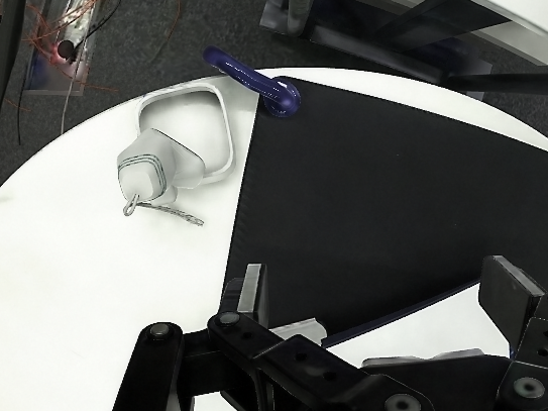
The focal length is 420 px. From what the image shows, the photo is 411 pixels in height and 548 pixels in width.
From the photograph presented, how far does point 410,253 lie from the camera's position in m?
0.389

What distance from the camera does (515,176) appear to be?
0.365 m

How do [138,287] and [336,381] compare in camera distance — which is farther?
[138,287]

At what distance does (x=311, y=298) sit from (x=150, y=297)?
165 millimetres

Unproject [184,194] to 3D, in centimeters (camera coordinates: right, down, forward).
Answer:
(-8.4, -1.0, 38.2)

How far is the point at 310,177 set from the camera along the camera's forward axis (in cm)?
37.2

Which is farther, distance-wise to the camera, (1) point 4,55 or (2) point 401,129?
(2) point 401,129

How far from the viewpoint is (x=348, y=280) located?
0.398 meters

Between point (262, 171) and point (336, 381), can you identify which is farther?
point (262, 171)

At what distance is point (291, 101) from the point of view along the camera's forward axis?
336mm

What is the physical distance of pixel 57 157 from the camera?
1.233 ft

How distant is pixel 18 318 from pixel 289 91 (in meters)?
0.408

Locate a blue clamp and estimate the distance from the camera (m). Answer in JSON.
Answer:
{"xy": [283, 90], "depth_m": 0.325}

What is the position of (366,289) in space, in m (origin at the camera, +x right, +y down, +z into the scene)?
(0.092, 0.083, 0.400)

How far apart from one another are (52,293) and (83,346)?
7.3cm

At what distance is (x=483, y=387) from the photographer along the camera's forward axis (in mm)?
77

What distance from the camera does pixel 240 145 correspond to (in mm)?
369

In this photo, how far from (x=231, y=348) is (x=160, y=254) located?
31.8 centimetres
